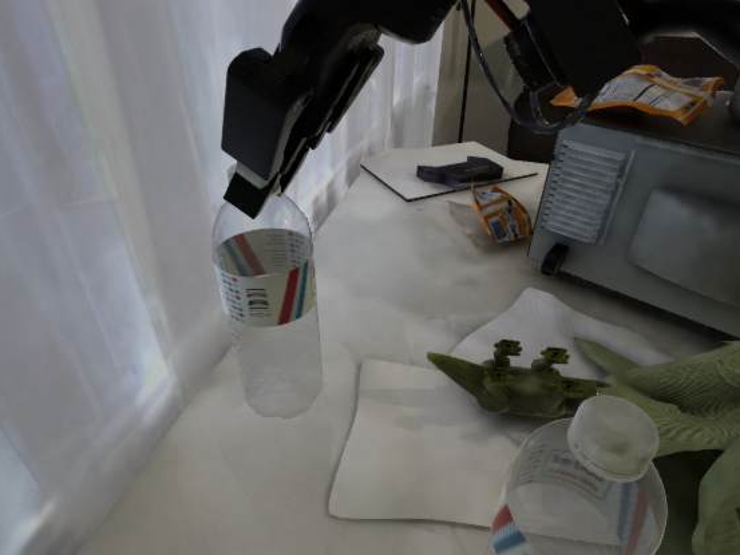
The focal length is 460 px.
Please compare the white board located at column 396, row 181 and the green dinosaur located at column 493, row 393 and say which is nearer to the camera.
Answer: The green dinosaur
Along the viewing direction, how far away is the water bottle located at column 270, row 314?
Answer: About 29.5 centimetres
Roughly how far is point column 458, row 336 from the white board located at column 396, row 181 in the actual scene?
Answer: About 40.4 centimetres
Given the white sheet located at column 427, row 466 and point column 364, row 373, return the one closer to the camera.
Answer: The white sheet located at column 427, row 466
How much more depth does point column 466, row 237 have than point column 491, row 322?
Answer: About 17.4 centimetres
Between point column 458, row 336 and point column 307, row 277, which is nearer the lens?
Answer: Point column 307, row 277
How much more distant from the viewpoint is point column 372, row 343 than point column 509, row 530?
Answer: About 28.2 centimetres
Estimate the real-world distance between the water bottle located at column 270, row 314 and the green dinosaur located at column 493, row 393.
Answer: About 20.5 centimetres
